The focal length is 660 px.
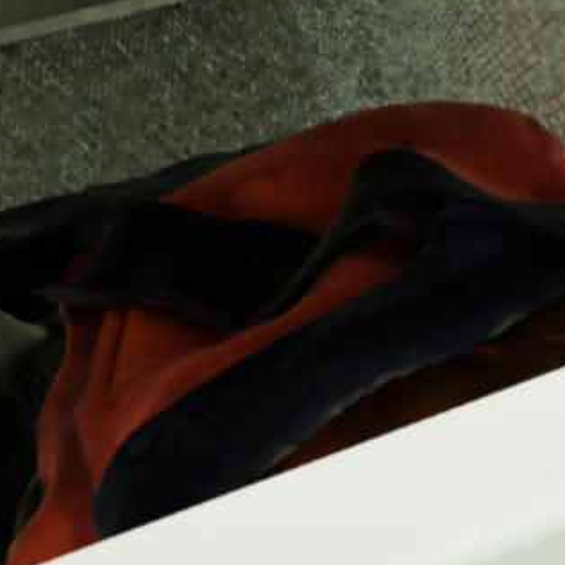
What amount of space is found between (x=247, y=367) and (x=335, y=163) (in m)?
0.08

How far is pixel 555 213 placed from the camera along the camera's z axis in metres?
0.12

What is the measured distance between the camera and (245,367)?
104mm

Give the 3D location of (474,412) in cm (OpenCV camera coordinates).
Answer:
(1.2, 0.8, 3.9)

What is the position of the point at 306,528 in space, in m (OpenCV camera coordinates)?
(0.002, 0.013, 0.036)

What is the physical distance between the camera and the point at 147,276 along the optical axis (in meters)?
0.17

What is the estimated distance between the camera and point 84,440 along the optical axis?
0.444ft

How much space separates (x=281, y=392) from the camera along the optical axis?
92 millimetres

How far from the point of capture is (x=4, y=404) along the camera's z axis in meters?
0.21

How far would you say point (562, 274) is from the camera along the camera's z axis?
0.10 m

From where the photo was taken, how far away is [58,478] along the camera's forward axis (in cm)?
13.8

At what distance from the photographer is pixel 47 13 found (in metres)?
0.56

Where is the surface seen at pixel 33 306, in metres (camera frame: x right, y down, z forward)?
(-0.104, 0.010, 0.317)
